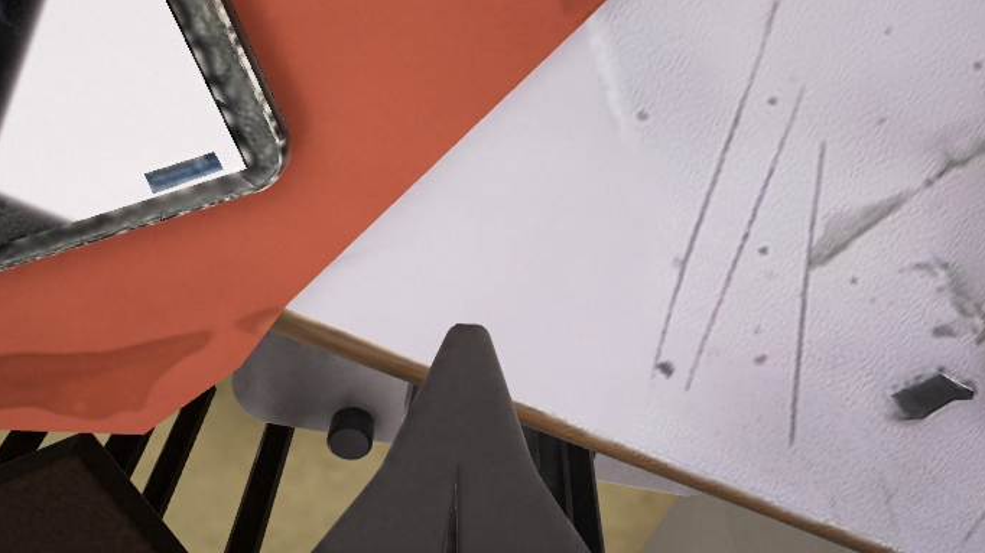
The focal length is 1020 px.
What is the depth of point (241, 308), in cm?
20.0
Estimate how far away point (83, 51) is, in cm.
16.8
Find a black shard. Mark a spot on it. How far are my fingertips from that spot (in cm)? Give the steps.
Where the fingertips would meet: at (469, 354), depth ≈ 13.6 cm
Black shard: at (933, 387), depth ≈ 20.9 cm
Forward = object depth - fingertip depth = 20.9 - 13.6 = 7.3 cm
Right of the fingertips ≈ 9.2 cm
Down from the fingertips ≈ 1.7 cm
Distance = √(forward² + right² + down²) = √(7.3² + 9.2² + 1.7²) = 11.9 cm
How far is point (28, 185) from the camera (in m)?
0.179
